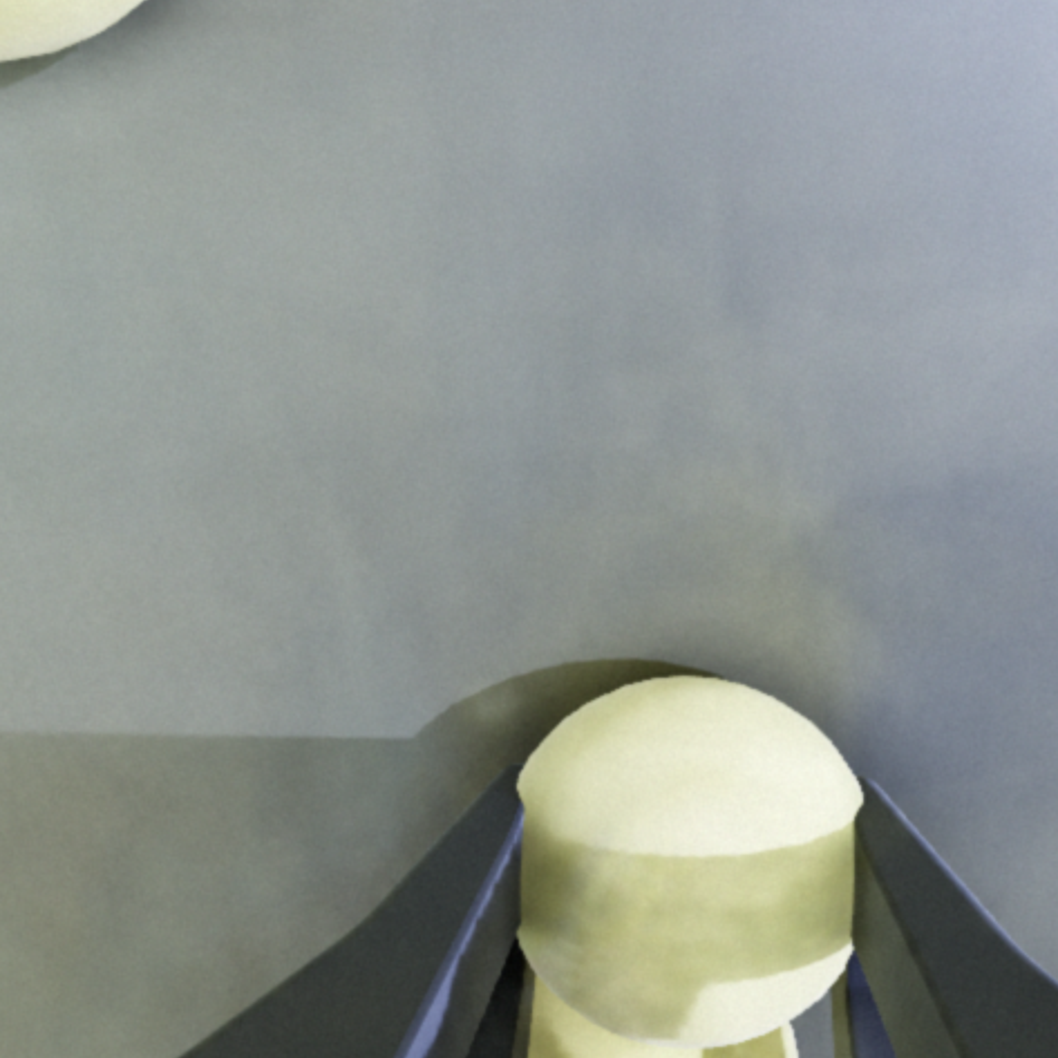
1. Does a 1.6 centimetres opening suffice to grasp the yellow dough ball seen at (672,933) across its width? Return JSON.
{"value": false}
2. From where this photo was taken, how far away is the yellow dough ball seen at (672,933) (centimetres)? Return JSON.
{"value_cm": 9.4}
